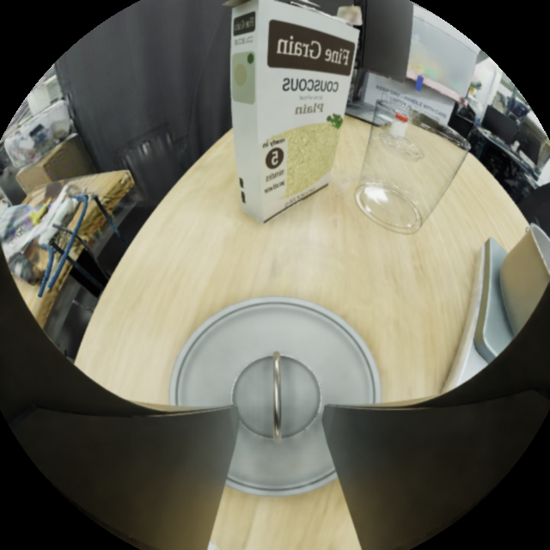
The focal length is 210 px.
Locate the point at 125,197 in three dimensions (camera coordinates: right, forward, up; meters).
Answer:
(-1.243, 1.357, 0.645)

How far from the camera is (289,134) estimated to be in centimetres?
12.1

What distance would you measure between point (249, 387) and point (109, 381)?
9.8cm

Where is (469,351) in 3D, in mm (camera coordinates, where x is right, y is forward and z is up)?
(133, 93, -52)

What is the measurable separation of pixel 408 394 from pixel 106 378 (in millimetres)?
196

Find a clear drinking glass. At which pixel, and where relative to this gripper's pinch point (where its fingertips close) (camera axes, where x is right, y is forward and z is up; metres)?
(432, 154), offset (0.104, 0.016, 0.145)

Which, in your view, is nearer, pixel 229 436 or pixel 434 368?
pixel 229 436

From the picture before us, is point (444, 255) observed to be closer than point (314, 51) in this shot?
No

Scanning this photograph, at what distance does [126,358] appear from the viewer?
0.107 meters

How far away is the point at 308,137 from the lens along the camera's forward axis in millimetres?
134

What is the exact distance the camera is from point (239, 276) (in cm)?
14.3

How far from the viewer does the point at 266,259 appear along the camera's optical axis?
151 mm

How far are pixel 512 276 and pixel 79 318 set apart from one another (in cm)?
162.3

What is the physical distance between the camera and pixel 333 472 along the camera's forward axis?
7.3 centimetres

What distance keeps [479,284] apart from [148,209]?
1791mm

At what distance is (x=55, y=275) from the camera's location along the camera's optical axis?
7.37 inches

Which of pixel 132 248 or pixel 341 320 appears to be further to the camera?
pixel 132 248

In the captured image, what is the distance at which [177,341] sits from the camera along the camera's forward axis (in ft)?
0.383
